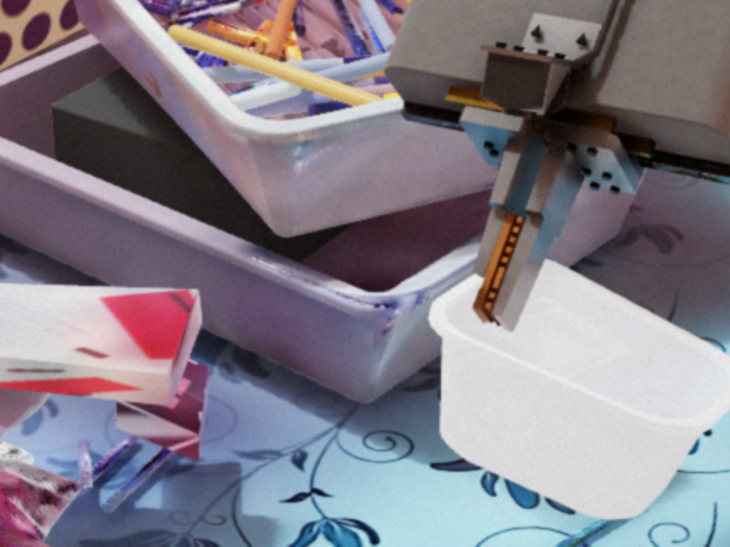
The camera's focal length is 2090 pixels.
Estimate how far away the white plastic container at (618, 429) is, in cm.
69.4
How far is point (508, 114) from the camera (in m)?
0.74
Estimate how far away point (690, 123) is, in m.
0.73
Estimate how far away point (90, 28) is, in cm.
113.3
